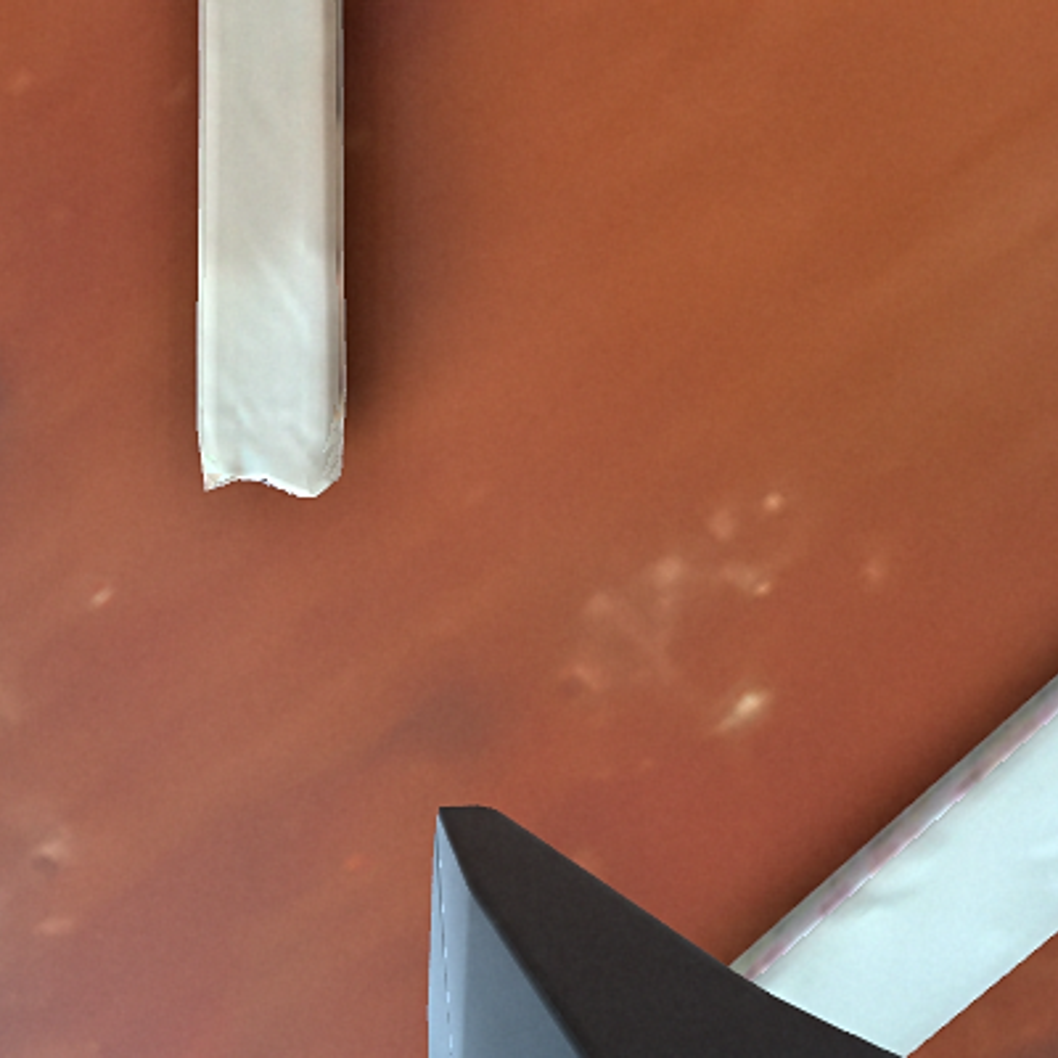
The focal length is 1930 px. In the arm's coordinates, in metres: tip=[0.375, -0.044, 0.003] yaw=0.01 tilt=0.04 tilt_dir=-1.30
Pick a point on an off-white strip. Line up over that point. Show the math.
Off-white strip: at (297, 43)
Going straight down, the gripper lands at: (182, 506)
Error right in the picture ≈ 0.008 m
Error up in the picture ≈ 0.034 m
Picture right, in the arm's axes = (cos(yaw), sin(yaw)) = (cos(0.01), sin(0.01)) = (1.000, 0.010)
Picture up, in the arm's axes = (-sin(yaw), cos(yaw)) = (-0.010, 1.000)
Move = error right × picture right + error up × picture up = 0.008 × (1.000, 0.010) + 0.034 × (-0.010, 1.000) = (0.008, 0.034) m
Goal = tip + move = (0.375, -0.044) + (0.008, 0.034) = (0.383, -0.010) m
Distance to move = √(0.008² + 0.034²) = 0.035 m
Lined up already (within 0.02 m)? 0.035 ≥ 0.02, so no
